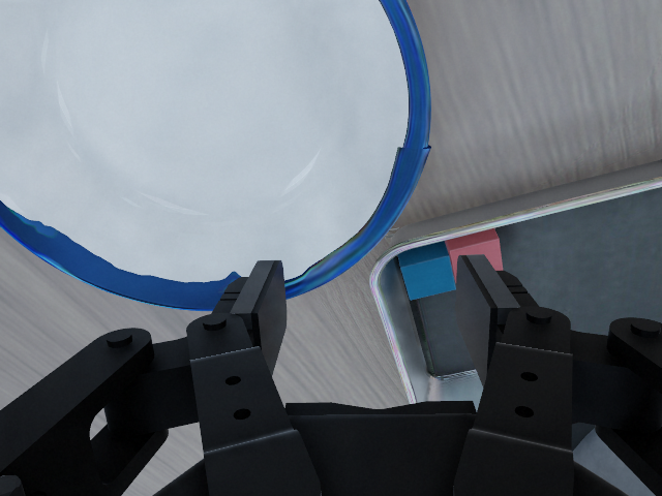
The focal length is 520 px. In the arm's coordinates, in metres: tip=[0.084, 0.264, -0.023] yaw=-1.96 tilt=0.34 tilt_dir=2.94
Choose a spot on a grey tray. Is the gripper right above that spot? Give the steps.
Grey tray: pixel (451, 223)
Where the gripper would land: (359, 213)
Error right in the picture ≈ 0.038 m
Error up in the picture ≈ -0.022 m
Picture right, in the arm's axes = (cos(yaw), sin(yaw)) = (cos(-1.96), sin(-1.96)) = (-0.379, -0.925)
Picture up, in the arm's axes = (-sin(yaw), cos(yaw)) = (0.925, -0.379)
Move = error right × picture right + error up × picture up = 0.038 × (-0.379, -0.925) + (-0.022) × (0.925, -0.379) = (-0.035, -0.027) m
Goal = tip + move = (0.084, 0.264) + (-0.035, -0.027) = (0.049, 0.237) m
Distance to move = √((-0.035)² + (-0.027)²) = 0.044 m
Lined up (within 0.02 m)? 0.044 ≥ 0.02, so no
